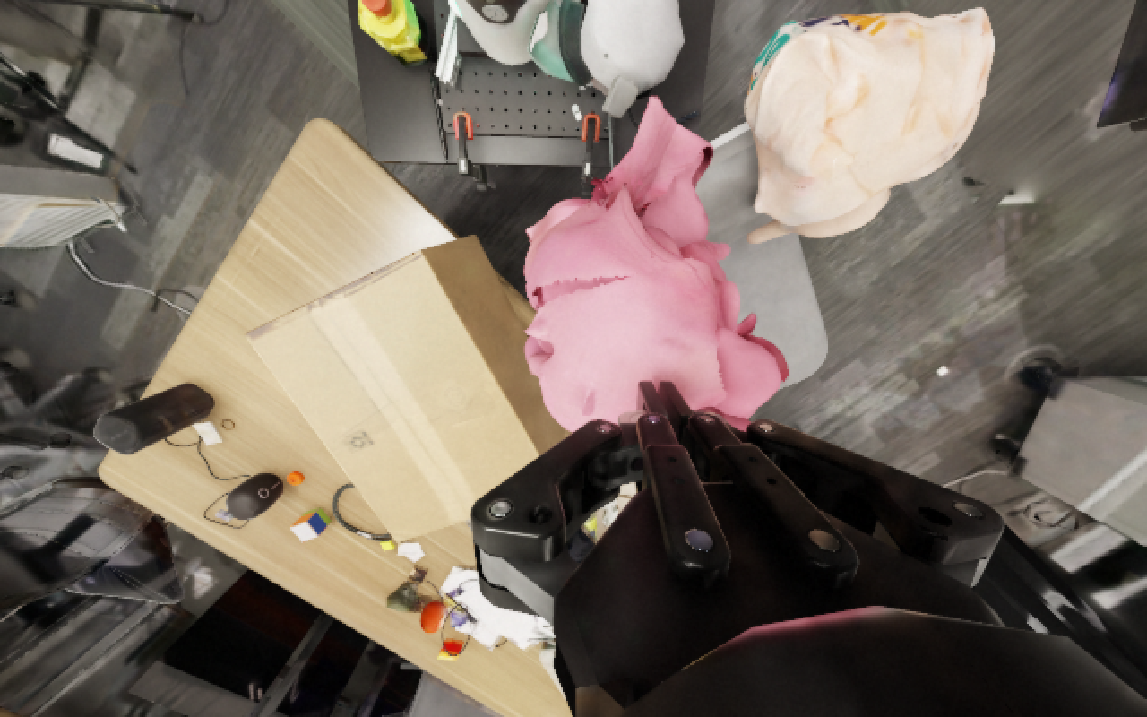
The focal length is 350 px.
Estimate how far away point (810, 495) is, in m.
0.12
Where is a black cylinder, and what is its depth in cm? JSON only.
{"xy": [119, 432], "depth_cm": 73.3}
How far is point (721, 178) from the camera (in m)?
0.41
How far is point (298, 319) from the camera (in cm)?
54.5
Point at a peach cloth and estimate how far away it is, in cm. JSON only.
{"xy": [850, 120], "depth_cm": 32.8}
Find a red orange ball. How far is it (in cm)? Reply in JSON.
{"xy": [436, 621], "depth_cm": 104.7}
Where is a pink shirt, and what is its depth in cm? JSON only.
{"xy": [604, 276], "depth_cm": 19.9}
